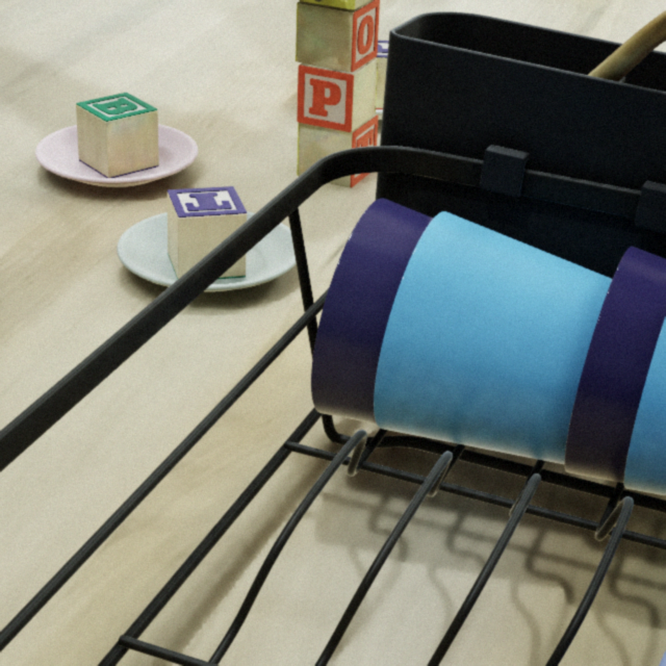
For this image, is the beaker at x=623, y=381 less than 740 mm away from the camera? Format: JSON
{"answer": true}
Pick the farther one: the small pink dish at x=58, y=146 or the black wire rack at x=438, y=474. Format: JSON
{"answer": "small pink dish"}
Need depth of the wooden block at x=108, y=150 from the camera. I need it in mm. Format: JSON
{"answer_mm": 719}
